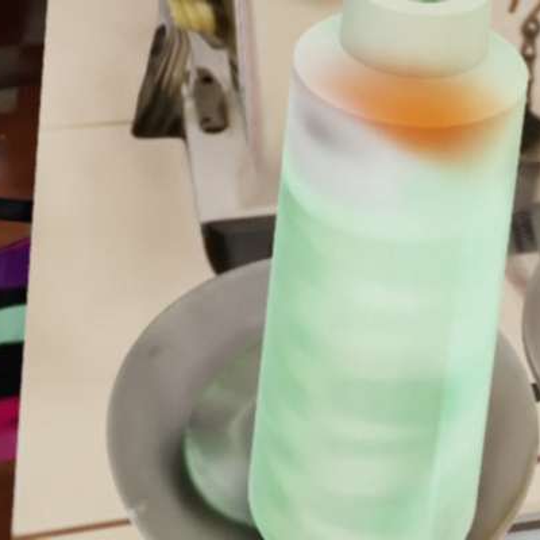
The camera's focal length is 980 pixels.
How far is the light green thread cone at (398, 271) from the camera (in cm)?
17.7
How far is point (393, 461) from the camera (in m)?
0.193
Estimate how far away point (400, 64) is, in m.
0.149
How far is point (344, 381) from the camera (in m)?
0.181
